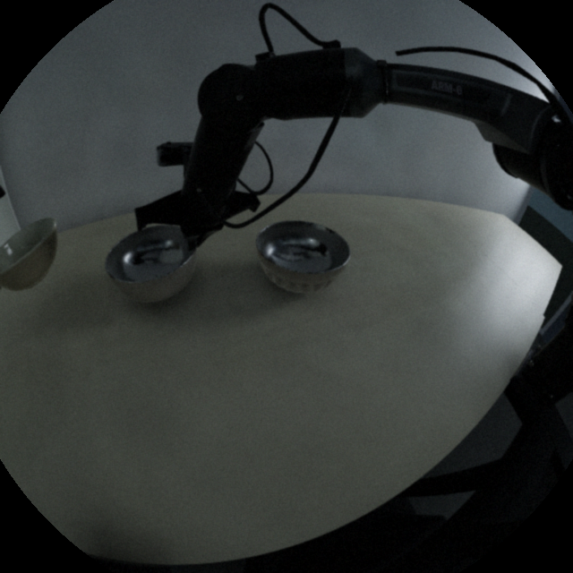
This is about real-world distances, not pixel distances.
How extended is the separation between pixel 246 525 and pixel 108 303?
34.2 centimetres

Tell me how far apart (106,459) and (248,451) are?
154mm

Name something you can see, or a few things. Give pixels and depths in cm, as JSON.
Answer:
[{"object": "steel bowl", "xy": [320, 252], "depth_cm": 38.2}]

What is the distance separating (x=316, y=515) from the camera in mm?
133

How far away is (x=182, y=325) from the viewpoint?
0.28 meters

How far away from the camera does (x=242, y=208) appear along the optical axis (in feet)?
0.92

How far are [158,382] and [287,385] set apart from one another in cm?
14.6

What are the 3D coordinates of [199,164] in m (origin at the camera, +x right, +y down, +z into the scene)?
(-0.080, -0.112, 0.180)

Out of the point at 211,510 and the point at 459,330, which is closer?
the point at 211,510

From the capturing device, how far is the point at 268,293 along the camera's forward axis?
0.34 m

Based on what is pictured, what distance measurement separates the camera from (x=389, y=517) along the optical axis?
39.3 centimetres

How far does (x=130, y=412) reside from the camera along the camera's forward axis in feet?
0.60

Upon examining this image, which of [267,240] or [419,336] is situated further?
[267,240]

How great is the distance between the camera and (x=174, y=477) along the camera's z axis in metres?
0.14

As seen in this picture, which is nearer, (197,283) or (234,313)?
(234,313)

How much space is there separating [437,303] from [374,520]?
70.4 cm

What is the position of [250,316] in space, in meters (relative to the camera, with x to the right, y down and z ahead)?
(-0.048, 0.040, 0.302)

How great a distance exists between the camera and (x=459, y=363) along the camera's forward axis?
0.26m
